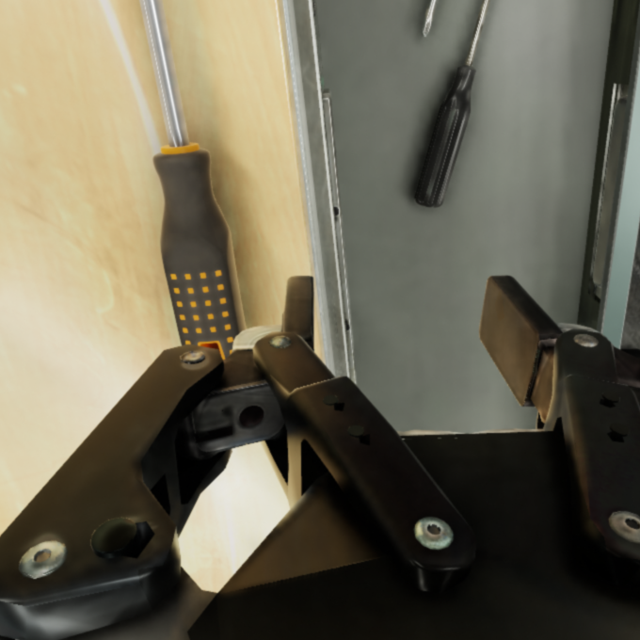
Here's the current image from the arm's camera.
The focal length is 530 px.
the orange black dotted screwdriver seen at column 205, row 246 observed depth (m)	0.211
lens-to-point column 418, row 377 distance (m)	0.512
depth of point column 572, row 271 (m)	0.458
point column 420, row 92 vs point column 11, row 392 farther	point column 420, row 92
